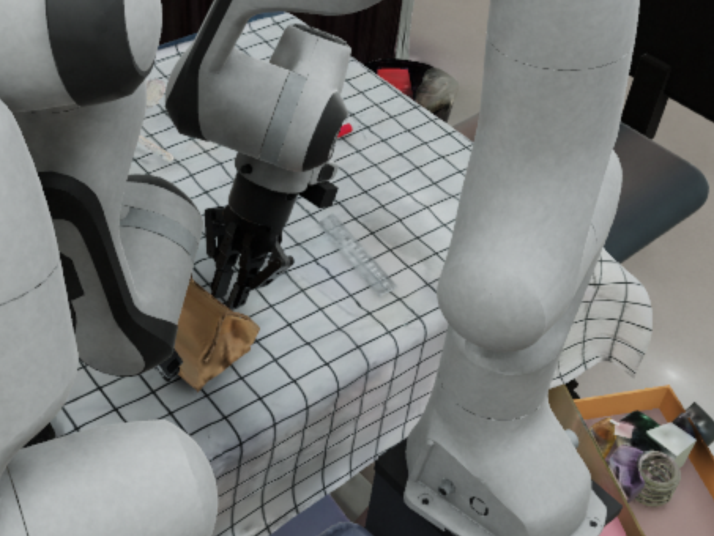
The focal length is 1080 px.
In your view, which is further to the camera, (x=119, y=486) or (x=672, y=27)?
(x=672, y=27)

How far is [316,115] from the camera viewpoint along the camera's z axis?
1070 millimetres

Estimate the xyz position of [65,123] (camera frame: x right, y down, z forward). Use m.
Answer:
(-0.204, -0.101, 0.745)

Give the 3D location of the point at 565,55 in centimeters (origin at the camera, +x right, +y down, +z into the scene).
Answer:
(14.8, -15.1, 77.8)

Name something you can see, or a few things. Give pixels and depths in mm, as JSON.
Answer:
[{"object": "clear ruler", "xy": [361, 265], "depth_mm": 1394}]

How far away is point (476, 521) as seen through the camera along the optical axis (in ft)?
3.641

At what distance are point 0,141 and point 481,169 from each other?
42.9 centimetres

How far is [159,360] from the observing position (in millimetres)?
935

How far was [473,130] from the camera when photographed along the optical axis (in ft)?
6.708

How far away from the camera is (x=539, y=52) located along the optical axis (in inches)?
30.77

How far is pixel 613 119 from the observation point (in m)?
0.835

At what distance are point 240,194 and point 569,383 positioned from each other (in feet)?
3.544

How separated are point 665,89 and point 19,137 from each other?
168.8cm

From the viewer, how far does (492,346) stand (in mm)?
883

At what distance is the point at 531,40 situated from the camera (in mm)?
779

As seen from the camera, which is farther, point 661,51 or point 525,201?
point 661,51

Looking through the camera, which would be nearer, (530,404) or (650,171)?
(530,404)

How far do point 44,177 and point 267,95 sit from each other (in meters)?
0.342
